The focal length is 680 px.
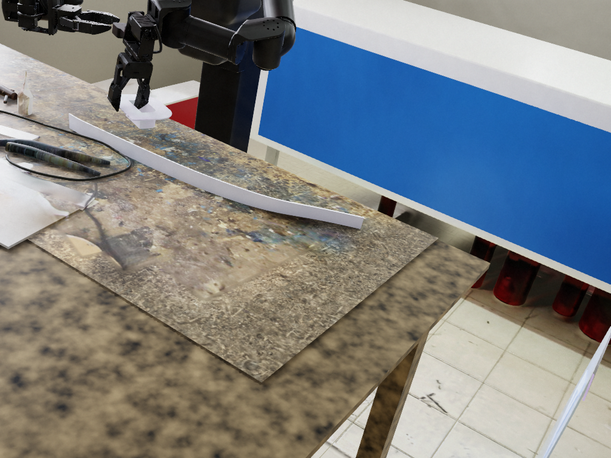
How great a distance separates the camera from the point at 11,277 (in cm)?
123.0

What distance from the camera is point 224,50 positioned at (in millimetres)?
1753

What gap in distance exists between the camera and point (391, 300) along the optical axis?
141.2cm

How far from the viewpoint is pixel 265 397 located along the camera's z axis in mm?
1081

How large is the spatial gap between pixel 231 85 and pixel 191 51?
225 millimetres

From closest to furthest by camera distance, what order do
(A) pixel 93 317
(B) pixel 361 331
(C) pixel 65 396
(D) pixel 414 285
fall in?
(C) pixel 65 396 → (A) pixel 93 317 → (B) pixel 361 331 → (D) pixel 414 285

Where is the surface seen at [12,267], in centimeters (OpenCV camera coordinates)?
(-54.4, 7.1, 125.8)

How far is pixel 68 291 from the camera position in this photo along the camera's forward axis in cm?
122.7

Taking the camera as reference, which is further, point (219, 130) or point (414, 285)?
point (219, 130)

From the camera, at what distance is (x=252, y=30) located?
67.42 inches

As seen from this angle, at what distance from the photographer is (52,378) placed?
1029mm

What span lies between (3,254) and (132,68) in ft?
2.27

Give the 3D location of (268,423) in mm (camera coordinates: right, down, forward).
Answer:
(-56, 297, 1032)

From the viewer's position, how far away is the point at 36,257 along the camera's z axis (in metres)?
1.30

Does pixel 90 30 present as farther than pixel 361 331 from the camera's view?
Yes

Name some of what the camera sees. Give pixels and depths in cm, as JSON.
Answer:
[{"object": "glue bottle", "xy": [23, 110], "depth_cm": 187.7}, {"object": "black cord", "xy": [56, 176], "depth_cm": 158.1}, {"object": "long white strip", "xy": [293, 210], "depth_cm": 164.5}]

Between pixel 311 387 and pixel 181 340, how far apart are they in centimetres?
23.7

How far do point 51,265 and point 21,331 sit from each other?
0.21 metres
